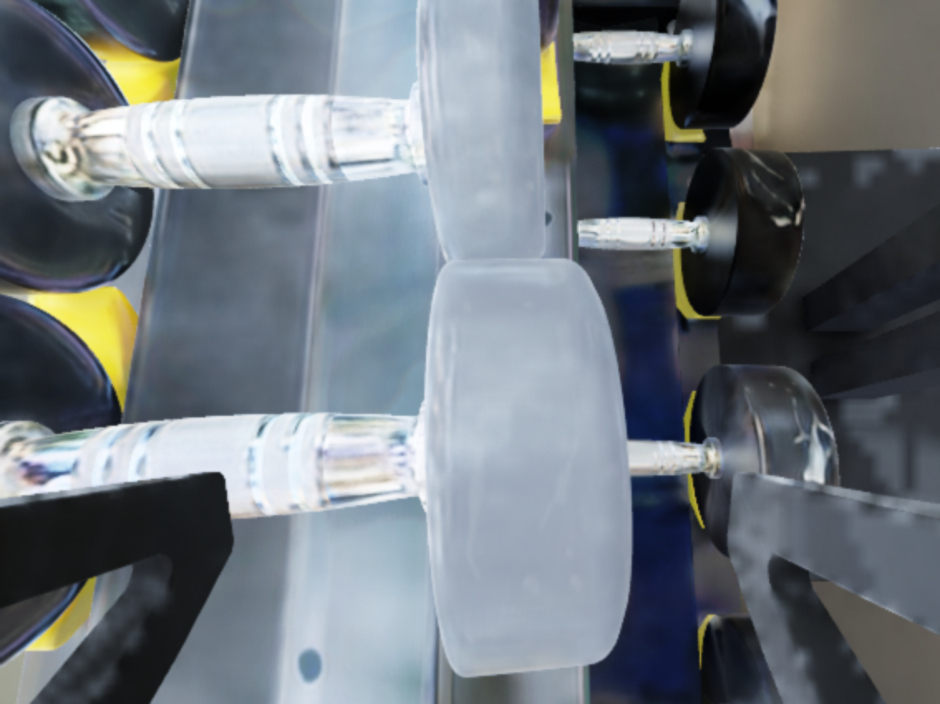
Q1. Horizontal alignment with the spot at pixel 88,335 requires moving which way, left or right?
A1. left

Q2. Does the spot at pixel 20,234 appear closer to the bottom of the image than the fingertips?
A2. no

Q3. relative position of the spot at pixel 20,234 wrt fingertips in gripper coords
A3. left 17.4 centimeters, up 4.2 centimeters, forward 11.5 centimeters

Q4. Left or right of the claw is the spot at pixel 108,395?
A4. left

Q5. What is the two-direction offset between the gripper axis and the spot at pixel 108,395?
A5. left 17.0 centimeters, down 2.5 centimeters

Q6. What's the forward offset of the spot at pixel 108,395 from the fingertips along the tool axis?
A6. 13.4 centimeters

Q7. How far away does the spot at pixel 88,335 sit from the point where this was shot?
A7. 23.7 centimeters

